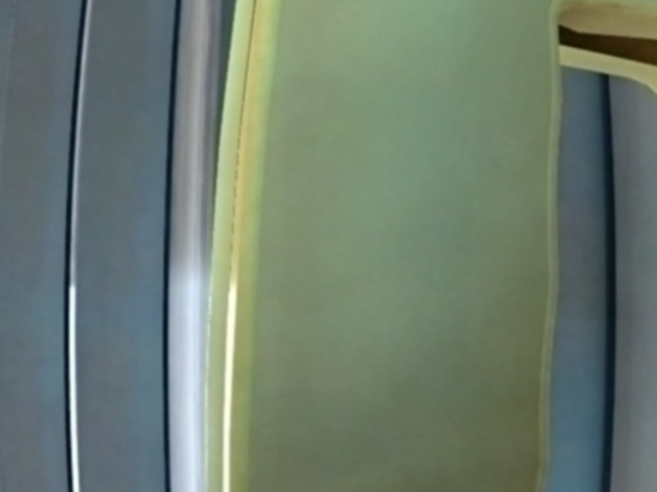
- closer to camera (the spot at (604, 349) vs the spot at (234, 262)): spot at (234, 262)
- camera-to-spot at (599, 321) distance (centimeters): 65
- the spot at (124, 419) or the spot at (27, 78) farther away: spot at (27, 78)
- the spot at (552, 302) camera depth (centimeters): 8
